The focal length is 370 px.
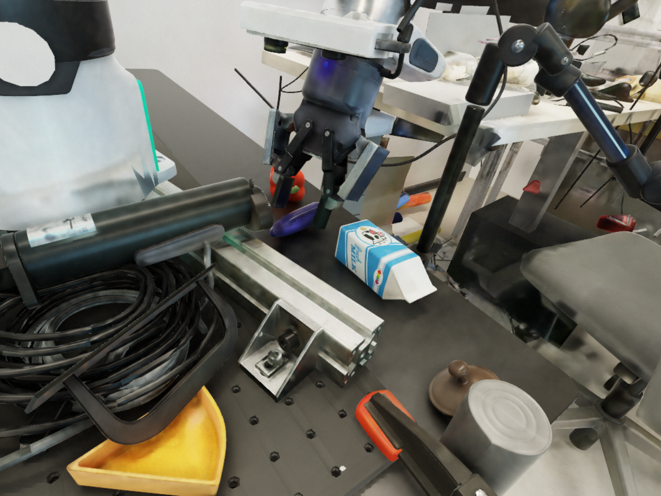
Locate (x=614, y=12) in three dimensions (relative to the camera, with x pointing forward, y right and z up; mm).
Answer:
(680, 507, 422)

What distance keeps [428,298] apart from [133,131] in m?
0.303

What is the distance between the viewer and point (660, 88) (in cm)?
97.3

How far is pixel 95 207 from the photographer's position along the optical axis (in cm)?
26.2

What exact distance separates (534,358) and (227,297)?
268 millimetres

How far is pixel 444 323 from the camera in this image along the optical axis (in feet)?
1.127

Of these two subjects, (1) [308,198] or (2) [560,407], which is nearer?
(2) [560,407]

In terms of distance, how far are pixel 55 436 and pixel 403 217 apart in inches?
77.69

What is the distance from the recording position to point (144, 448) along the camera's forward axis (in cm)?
19.4

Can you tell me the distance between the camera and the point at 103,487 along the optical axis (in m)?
0.179

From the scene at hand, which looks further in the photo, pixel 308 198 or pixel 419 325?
pixel 308 198

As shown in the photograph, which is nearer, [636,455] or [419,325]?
[419,325]

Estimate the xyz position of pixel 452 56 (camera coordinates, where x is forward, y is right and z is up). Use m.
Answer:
(0.571, 0.186, 0.293)

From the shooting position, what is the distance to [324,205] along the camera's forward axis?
0.389 m

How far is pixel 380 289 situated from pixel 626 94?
95.4 cm

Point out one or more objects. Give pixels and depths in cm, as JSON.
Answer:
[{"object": "black orange clamp", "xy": [438, 467], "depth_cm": 19.5}, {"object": "purple eggplant", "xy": [303, 216], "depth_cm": 42.3}, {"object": "black cylinder", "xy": [63, 258], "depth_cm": 23.3}, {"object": "milk carton", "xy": [394, 275], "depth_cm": 33.3}]

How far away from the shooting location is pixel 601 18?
69.1 centimetres

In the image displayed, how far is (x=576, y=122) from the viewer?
0.658 meters
